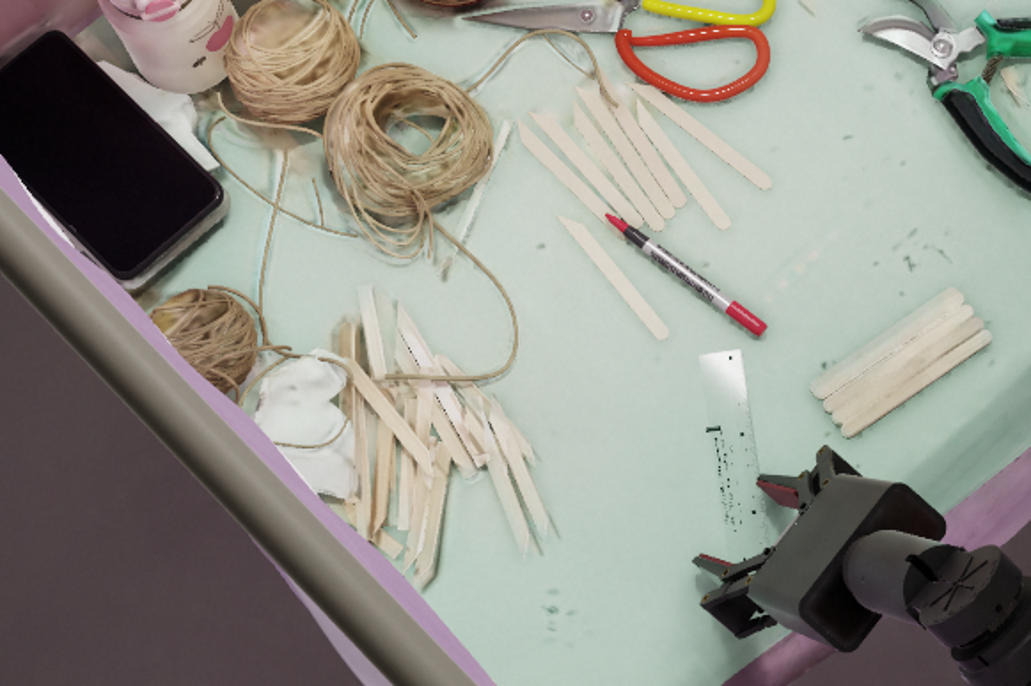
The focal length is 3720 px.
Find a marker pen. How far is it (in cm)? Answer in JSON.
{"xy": [712, 295], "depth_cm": 234.6}
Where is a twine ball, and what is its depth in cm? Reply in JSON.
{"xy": [277, 82], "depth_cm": 234.0}
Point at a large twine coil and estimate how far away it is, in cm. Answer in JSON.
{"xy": [396, 178], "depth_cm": 235.5}
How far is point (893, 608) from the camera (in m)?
2.005
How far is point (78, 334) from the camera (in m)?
1.474
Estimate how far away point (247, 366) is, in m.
2.319
